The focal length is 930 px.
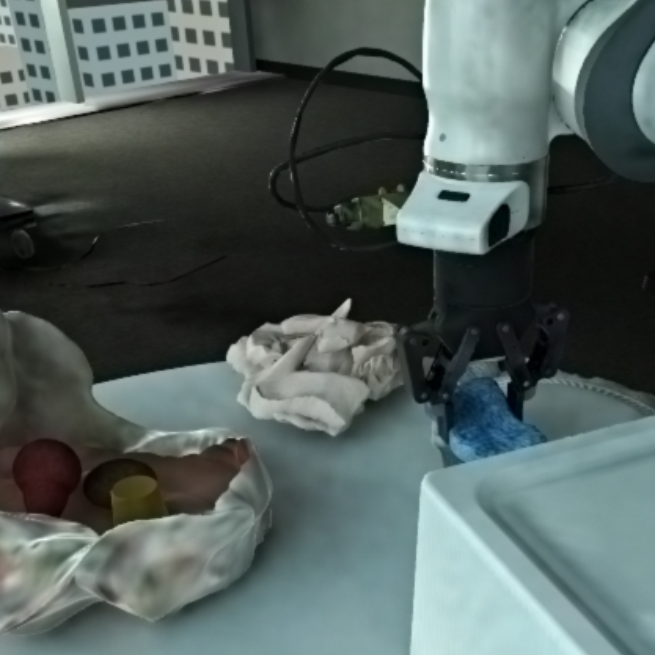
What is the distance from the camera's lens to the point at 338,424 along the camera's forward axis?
2.990 feet

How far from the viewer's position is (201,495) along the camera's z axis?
85.7 cm

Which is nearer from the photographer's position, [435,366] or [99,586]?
[99,586]

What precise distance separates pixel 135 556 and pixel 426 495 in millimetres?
217

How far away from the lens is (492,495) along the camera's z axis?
54.9cm

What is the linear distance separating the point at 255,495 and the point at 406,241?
0.23 meters

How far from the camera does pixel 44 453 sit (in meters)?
0.79

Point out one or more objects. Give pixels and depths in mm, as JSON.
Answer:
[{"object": "crumpled pale cloth", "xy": [292, 376], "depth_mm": 939}]

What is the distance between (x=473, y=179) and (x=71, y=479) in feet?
1.36

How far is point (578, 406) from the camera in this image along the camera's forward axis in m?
0.89

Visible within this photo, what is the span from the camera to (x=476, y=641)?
1.694 feet

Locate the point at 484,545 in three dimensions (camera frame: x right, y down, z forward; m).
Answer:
(0.086, 0.119, 0.495)

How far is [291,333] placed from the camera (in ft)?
3.30

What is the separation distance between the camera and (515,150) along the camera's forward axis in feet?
2.12

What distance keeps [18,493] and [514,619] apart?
21.73 inches

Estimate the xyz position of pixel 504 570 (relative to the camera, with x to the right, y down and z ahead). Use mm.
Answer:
(94, 128, 474)
